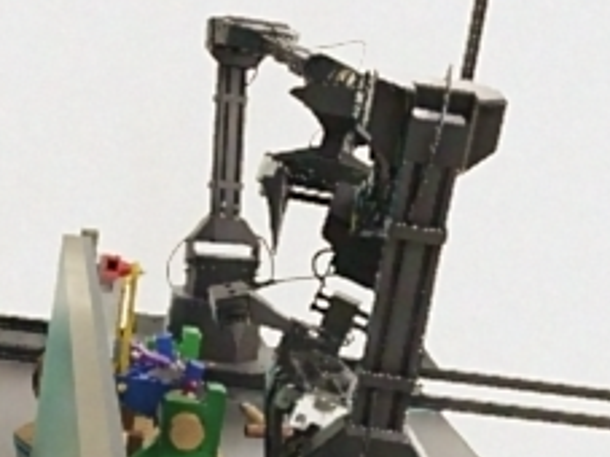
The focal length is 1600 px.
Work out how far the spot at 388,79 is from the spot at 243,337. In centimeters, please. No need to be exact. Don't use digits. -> One hundred centimetres.
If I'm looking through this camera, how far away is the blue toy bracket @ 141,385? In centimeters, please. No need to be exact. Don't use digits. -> One hundred fifty-nine centimetres.
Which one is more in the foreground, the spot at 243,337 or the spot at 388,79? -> The spot at 388,79.
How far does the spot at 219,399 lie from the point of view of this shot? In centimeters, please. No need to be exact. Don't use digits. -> One hundred fifty-four centimetres.
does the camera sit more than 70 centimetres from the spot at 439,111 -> Yes.
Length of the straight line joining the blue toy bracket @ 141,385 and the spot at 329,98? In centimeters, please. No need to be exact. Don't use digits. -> Thirty-seven centimetres.
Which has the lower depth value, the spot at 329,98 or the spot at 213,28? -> The spot at 329,98.
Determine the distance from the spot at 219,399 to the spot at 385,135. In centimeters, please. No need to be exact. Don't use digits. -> Forty-eight centimetres.
